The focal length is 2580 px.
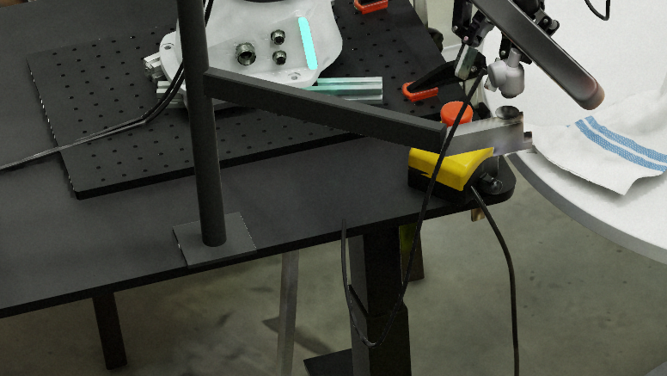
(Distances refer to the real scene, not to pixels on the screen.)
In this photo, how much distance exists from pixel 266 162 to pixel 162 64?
0.653ft

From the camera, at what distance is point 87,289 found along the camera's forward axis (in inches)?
113.09

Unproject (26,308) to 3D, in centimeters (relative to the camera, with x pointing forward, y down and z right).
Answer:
(286.5, 13.4, -34.2)

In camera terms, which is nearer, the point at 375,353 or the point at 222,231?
the point at 222,231

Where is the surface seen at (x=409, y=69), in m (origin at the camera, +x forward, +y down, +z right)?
(3.154, -0.145, 0.093)

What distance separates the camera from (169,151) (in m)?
3.046

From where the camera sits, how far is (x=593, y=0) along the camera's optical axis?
3421 mm

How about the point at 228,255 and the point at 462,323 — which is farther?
the point at 462,323

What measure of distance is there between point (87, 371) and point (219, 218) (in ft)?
3.668

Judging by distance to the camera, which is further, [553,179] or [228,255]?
[553,179]

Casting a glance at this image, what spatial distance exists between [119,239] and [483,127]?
495 millimetres

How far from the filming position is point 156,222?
9.712ft

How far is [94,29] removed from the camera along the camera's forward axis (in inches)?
129.24

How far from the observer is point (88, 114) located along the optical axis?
3116mm

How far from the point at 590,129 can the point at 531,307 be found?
92.8 cm

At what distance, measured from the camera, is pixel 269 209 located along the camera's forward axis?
9.737 feet

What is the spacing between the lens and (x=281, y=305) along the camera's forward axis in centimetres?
381.0

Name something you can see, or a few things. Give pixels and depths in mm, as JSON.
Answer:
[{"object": "white towel", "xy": [590, 151], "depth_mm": 3122}]
